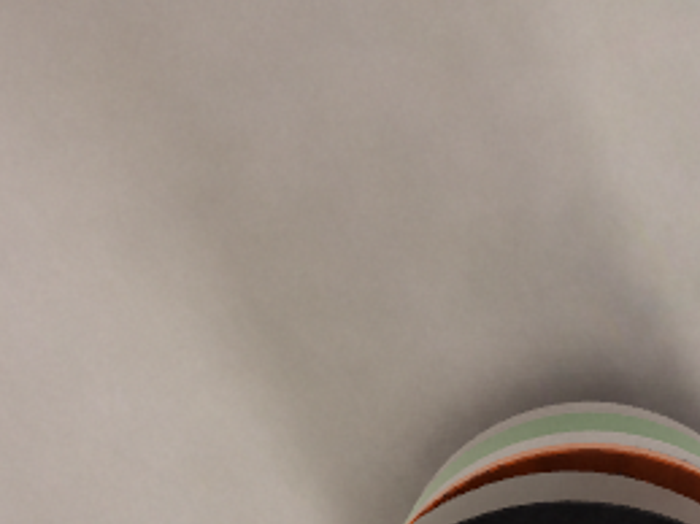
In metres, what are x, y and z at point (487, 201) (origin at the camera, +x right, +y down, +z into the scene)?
(0.018, -0.008, 0.163)

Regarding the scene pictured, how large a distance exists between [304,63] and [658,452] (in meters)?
0.072

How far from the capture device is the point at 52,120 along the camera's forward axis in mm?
173

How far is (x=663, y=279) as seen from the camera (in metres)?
0.159

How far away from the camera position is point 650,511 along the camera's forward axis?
0.341ft

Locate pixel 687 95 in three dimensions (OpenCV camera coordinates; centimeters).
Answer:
(4.3, -2.2, 15.8)

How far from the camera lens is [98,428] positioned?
17.3 centimetres

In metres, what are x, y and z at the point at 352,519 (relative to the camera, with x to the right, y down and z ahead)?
(0.000, 0.035, 0.168)

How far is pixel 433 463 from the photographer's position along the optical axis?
16.5cm

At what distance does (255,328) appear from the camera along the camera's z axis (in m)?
0.169

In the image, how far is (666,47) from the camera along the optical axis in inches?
6.24

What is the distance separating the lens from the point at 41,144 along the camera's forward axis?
17.3 centimetres

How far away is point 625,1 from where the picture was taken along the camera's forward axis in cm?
15.9
